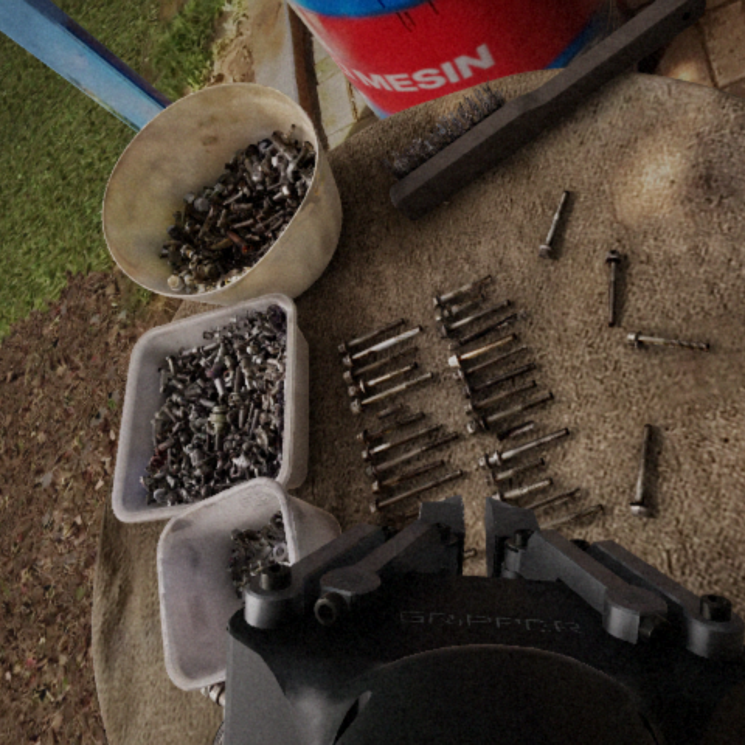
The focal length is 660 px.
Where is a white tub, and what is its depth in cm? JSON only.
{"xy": [137, 224], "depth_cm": 49.5}
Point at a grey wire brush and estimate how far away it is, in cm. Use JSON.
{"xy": [579, 81], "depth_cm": 42.4}
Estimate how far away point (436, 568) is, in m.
0.155
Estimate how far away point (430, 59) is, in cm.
114.5
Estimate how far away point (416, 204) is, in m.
0.468
